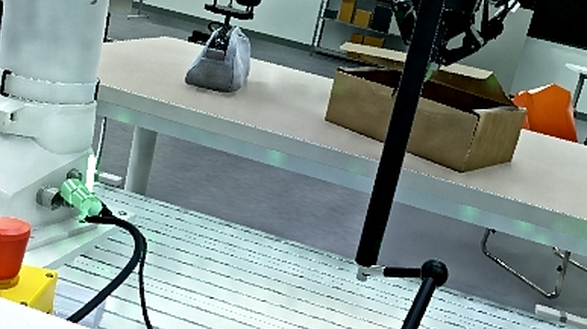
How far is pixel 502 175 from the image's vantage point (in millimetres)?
986

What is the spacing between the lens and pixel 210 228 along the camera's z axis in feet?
3.088

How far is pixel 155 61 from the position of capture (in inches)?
48.95

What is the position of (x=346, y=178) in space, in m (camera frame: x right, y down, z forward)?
(0.075, 0.018, 0.972)

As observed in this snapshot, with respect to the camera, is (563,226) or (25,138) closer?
(25,138)

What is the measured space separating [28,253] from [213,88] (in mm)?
450

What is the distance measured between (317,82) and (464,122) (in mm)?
530

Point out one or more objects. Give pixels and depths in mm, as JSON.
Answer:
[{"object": "grey zipper pouch", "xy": [228, 58], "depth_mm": 1085}]

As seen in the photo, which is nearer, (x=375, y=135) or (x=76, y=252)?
(x=76, y=252)

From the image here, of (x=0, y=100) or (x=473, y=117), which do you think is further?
(x=473, y=117)

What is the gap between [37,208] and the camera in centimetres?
76.1

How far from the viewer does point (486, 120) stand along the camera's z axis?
947 millimetres

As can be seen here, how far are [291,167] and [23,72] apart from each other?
38.9 centimetres

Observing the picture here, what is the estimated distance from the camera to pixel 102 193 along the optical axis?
97.8 cm

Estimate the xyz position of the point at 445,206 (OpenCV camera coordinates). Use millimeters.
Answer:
(207, 57, 945)

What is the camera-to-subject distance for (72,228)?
0.793 metres

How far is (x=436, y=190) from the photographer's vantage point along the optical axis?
89.5cm

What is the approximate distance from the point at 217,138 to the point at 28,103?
0.311m
